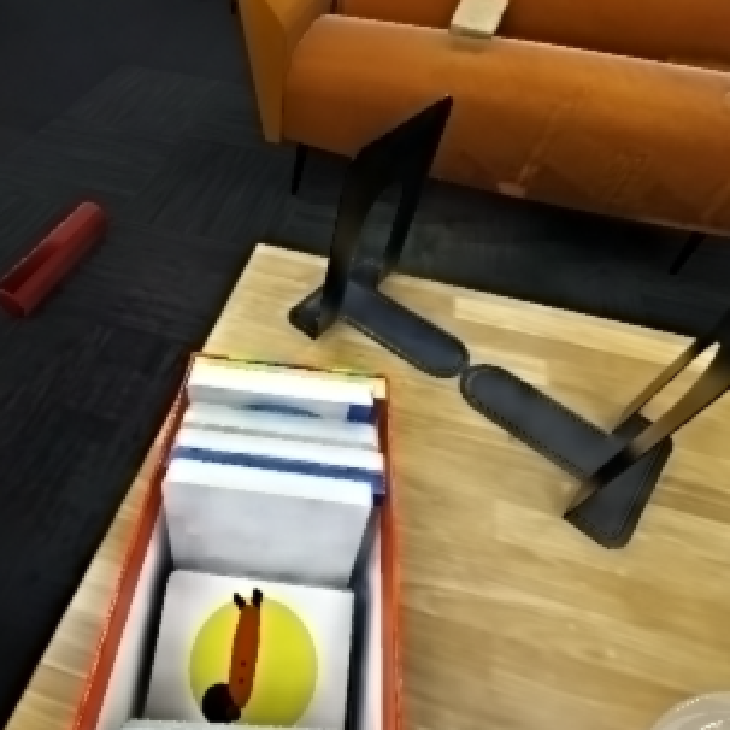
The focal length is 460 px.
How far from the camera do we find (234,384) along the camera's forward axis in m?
0.210

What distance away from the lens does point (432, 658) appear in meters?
0.249

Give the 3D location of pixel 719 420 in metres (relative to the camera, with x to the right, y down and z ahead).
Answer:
(0.253, 0.046, 0.401)

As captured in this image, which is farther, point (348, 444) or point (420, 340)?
point (420, 340)

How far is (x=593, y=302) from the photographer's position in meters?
1.683

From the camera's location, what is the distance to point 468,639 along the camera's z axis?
26.0cm

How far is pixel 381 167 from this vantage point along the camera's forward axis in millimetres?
296

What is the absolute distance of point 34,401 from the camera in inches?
40.96

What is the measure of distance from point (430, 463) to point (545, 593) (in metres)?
0.099

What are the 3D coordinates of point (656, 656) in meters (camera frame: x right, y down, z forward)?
(0.152, 0.163, 0.279)

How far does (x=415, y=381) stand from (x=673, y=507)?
0.185 meters

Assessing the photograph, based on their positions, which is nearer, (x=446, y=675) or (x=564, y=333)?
(x=446, y=675)

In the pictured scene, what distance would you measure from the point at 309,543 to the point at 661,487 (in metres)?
0.265

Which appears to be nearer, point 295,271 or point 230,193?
point 295,271

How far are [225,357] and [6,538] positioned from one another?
100.9 centimetres

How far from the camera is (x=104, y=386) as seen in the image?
1.110 m

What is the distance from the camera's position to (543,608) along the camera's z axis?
0.921 ft
